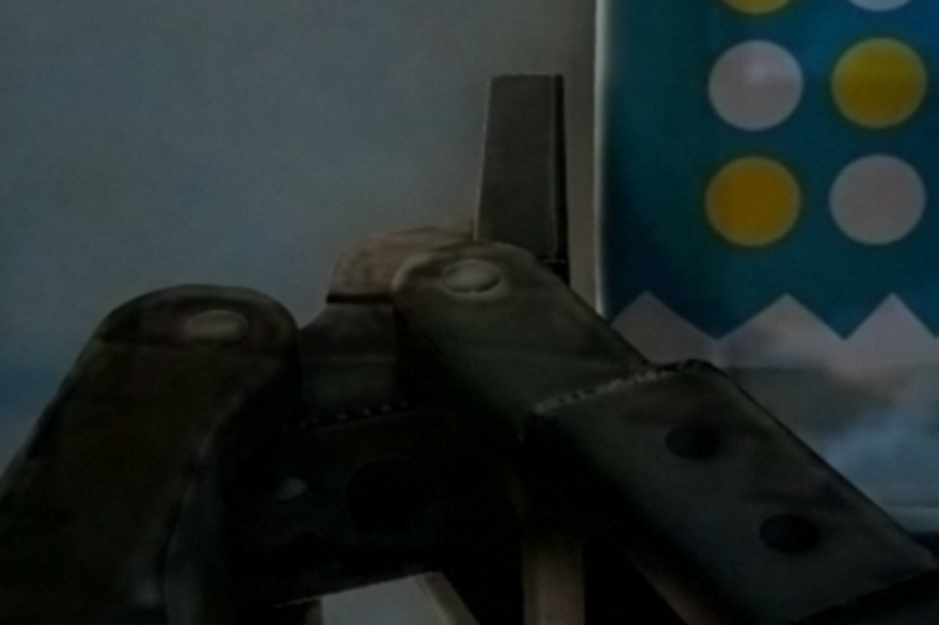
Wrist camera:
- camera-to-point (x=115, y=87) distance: 190 mm
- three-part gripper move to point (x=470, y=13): 42 mm left, then 5 mm up, then 19 mm forward
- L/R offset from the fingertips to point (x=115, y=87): 82 mm left
